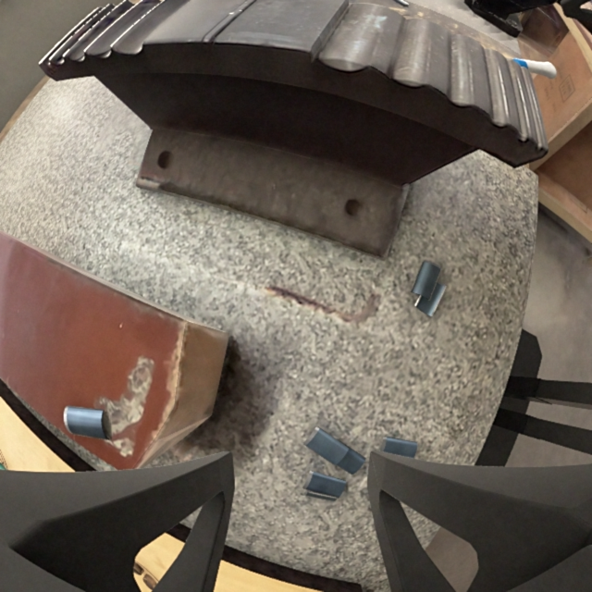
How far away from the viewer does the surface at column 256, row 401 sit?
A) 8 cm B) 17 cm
B
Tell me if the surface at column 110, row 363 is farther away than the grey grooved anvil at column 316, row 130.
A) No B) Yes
A
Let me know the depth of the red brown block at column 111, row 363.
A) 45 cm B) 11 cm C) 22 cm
B
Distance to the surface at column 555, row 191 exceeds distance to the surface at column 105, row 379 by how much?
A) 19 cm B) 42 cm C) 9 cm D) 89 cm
D
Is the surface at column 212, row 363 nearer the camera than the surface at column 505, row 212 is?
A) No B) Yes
B
